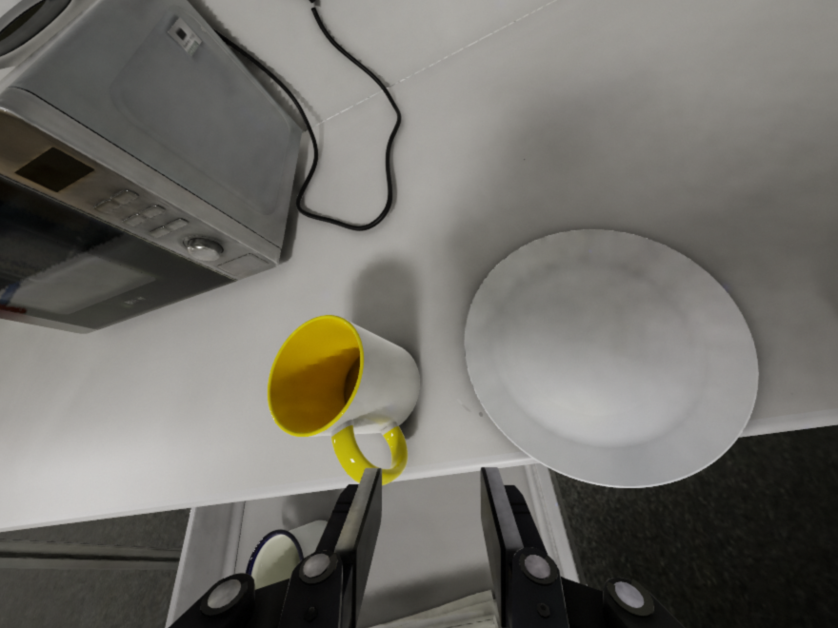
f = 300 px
Aligning the claw with the silver microwave near column 75, row 236 in the gripper's frame takes 37.5 centimetres to the left and 12.9 centimetres up.
In this image, the depth of the silver microwave near column 75, row 236 is roughly 30.9 centimetres.
Weighing pixel column 626, row 457 against pixel column 245, row 284, the one closer to the hand is pixel column 626, row 457.
